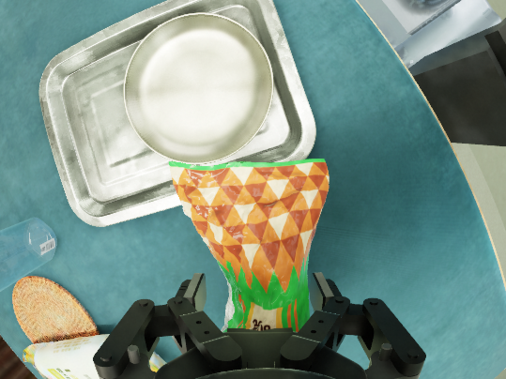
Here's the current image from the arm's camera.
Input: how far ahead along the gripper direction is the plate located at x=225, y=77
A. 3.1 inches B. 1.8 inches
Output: A
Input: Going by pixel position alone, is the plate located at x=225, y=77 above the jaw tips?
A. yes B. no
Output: A
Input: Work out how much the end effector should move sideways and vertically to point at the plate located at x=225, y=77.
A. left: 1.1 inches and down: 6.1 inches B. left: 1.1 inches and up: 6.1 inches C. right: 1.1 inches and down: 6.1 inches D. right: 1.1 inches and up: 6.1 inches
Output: B
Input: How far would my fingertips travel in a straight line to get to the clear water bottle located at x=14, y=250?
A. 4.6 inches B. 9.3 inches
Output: B
